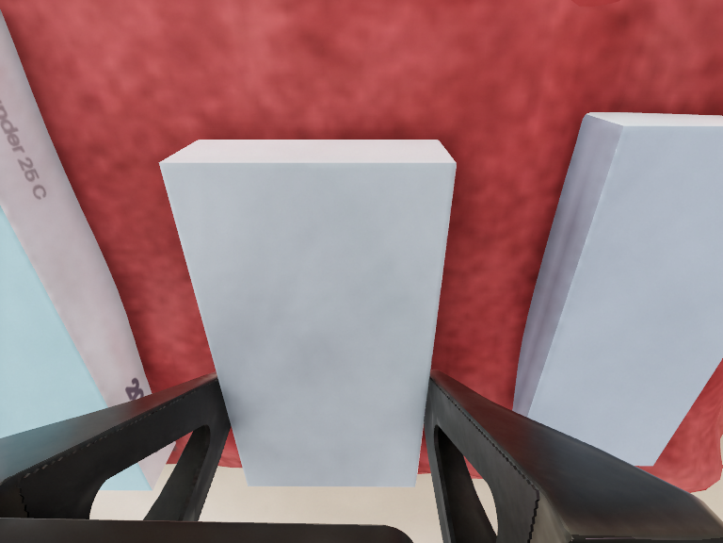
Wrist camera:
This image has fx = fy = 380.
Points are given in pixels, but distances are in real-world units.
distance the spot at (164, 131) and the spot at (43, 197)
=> Best guess: 3.3 cm.
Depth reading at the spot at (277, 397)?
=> About 10.5 cm from the camera.
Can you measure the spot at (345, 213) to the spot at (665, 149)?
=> Close to 6.6 cm.
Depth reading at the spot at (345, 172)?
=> Depth: 7.2 cm.
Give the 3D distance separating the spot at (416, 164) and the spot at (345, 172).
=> About 1.4 cm, straight-line.
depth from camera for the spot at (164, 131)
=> Its depth is about 9.7 cm.
